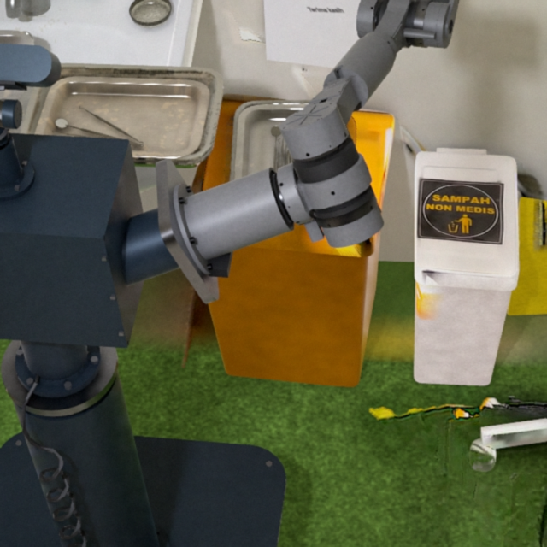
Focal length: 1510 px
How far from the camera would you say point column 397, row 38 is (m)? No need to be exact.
approx. 2.0 metres
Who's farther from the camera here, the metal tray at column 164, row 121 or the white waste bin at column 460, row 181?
the white waste bin
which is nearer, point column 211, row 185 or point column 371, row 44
point column 371, row 44
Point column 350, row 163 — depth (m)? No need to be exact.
approx. 1.8 metres
